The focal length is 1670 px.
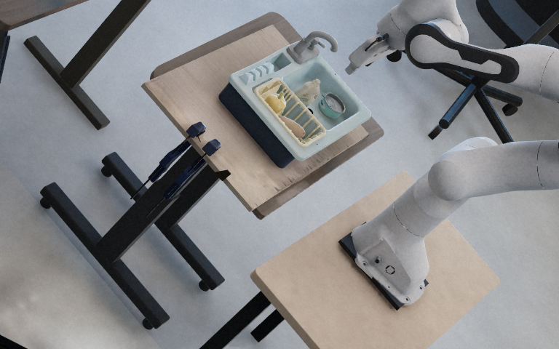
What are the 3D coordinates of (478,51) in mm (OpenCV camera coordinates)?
(429, -266, 3595)

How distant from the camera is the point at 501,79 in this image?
3596 mm

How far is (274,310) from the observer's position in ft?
15.021

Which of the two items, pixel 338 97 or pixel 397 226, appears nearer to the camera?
pixel 397 226

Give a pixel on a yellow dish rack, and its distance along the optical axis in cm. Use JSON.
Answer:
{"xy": [271, 84], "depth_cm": 400.1}

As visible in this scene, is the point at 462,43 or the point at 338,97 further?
the point at 338,97

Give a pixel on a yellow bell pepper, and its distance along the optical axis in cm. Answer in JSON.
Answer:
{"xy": [275, 102], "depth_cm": 391.0}

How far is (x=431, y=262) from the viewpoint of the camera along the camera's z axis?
4.124 metres

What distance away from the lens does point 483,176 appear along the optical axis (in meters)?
3.686

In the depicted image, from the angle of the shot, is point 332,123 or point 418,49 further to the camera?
point 332,123

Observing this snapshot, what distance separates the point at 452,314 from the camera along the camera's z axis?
4.039 metres

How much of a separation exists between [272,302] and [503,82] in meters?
0.695

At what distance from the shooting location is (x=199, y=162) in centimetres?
383.4

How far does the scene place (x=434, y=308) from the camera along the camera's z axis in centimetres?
400.6

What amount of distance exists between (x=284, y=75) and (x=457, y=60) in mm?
572

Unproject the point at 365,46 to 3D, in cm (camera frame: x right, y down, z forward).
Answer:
(19.1, -28.6, 373.2)

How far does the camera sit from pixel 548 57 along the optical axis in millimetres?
3588

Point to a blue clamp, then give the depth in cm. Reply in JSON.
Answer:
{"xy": [167, 195], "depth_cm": 388.1}

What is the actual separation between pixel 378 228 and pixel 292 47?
54.1 cm

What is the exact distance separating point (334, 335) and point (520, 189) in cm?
52.5
